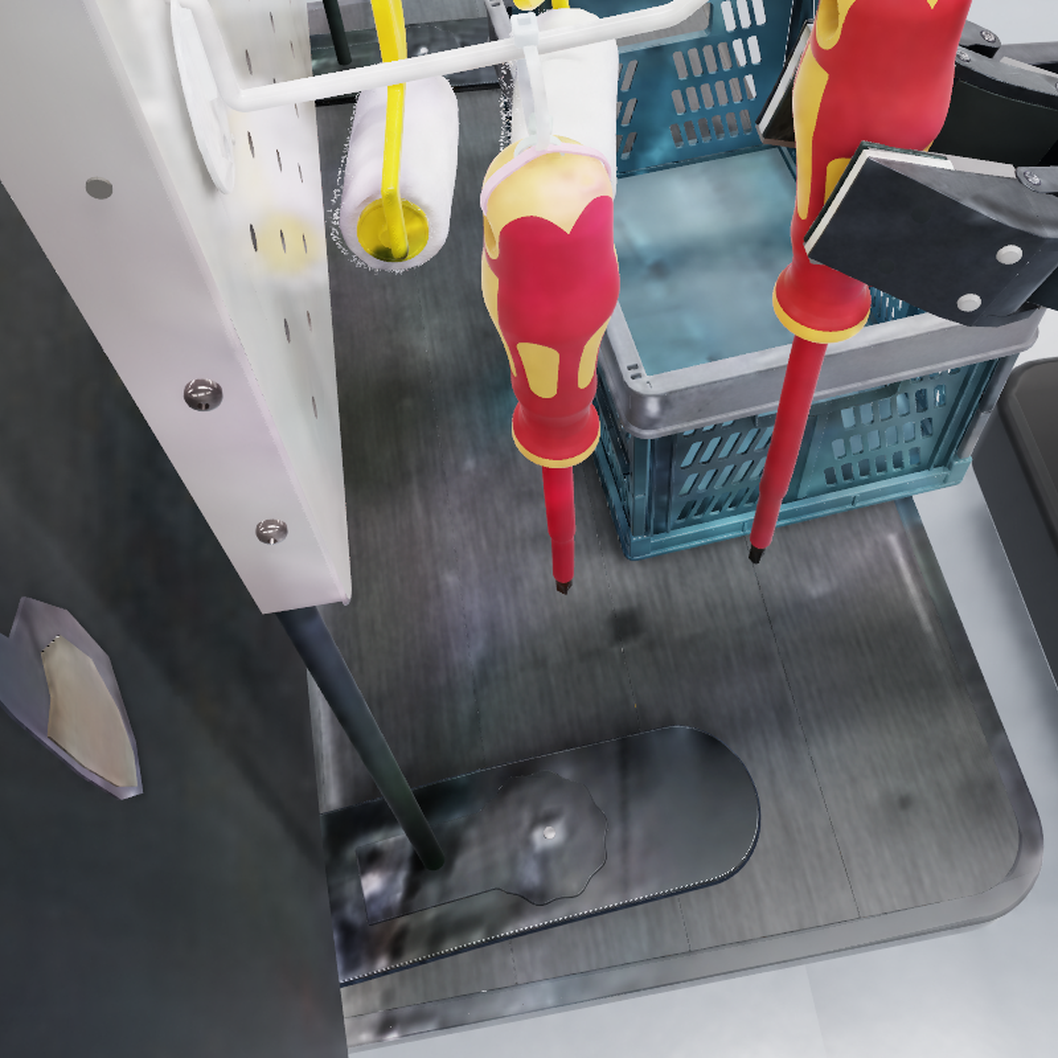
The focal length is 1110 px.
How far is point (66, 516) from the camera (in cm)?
26.0
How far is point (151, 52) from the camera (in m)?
0.170
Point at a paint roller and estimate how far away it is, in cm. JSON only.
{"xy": [390, 131], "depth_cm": 38.7}
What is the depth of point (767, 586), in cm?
59.3
